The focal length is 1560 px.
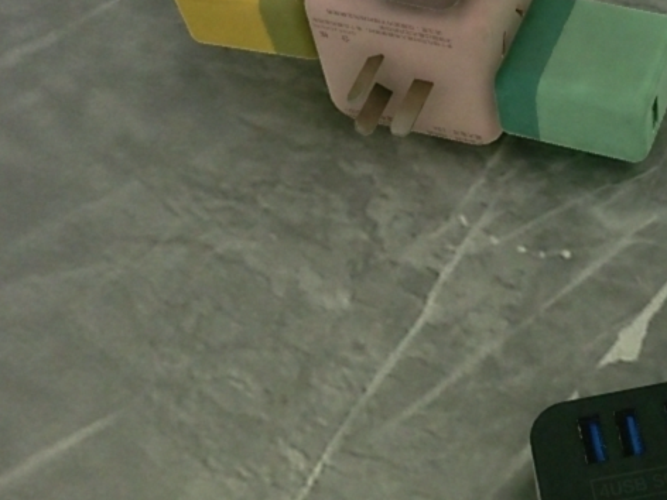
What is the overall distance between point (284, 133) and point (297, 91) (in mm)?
18

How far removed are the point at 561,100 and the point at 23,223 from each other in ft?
0.569

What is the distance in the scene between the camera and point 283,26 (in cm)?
46.9

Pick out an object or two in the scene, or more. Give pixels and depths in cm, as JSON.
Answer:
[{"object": "green plug", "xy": [604, 109], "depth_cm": 43.6}]

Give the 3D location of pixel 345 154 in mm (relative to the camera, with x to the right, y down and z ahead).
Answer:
(4, -30, 487)

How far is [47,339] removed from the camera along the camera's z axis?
0.467 m

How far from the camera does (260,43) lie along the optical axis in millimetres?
481

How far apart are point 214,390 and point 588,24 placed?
0.151 m

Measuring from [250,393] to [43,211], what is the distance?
101mm

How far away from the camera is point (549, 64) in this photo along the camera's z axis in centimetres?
44.6

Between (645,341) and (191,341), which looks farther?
(191,341)

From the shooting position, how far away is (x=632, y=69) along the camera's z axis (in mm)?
439

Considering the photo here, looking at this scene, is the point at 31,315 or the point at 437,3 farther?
the point at 31,315

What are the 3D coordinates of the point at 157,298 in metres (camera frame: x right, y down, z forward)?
(-0.052, 0.014, 0.468)

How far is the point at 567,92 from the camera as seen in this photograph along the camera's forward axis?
440 mm

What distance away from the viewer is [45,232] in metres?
0.492

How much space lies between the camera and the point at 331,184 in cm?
48.1
